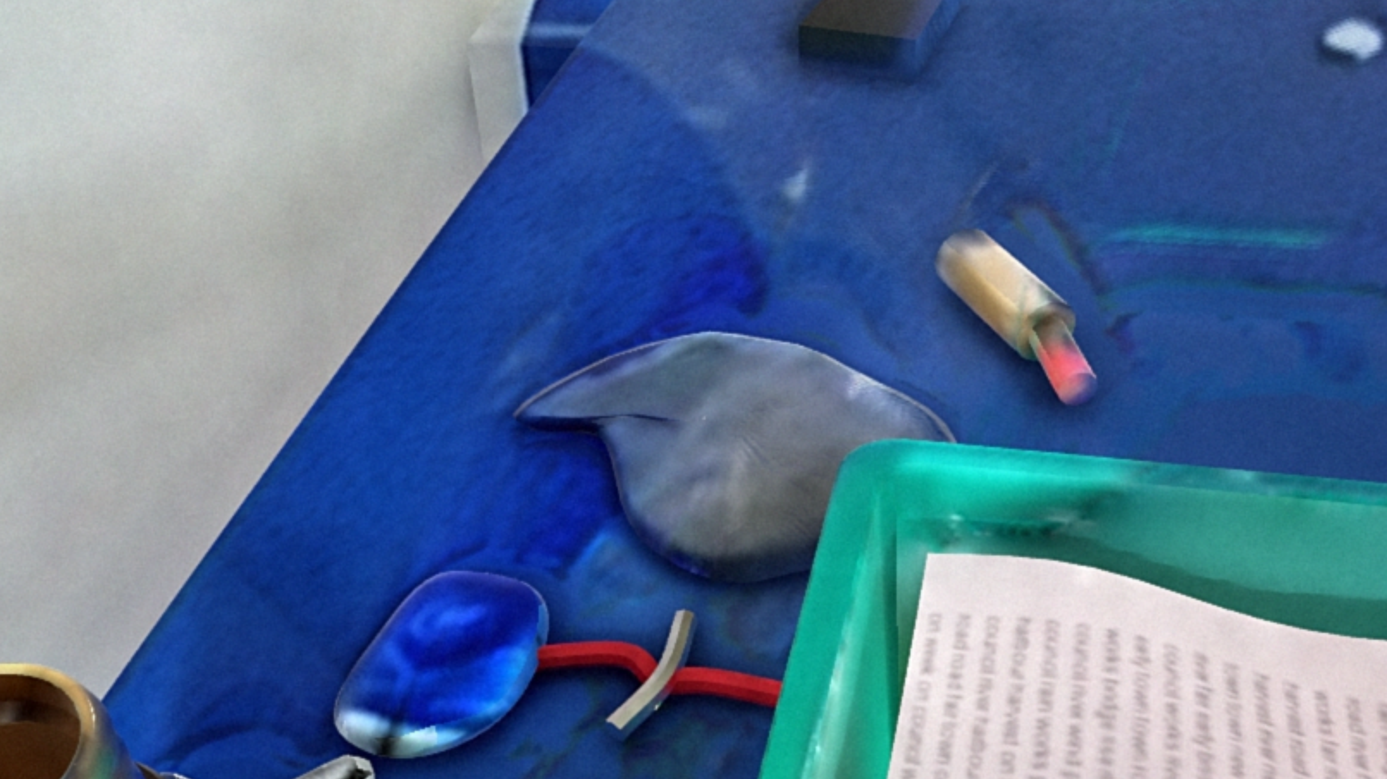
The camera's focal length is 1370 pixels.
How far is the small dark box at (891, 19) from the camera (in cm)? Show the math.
True span ≈ 10.3 cm
Opposite edges: (812, 8), (947, 28)
Span in the image = √((947 − 812)² + (28 − 8)²) = 136 px
Depth = focal length × true span / span in the image = 1370 × 10.3 / 136 = 103.8 cm
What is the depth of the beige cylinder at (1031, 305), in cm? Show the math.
True span ≈ 3.2 cm
Opposite edges: (1000, 336), (1049, 288)
Span in the image = √((1049 − 1000)² + (336 − 288)²) = 69 px
Depth = focal length × true span / span in the image = 1370 × 3.2 / 69 = 63.5 cm
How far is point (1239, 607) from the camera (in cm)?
37.5
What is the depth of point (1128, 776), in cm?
29.7
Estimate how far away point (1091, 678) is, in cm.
31.6
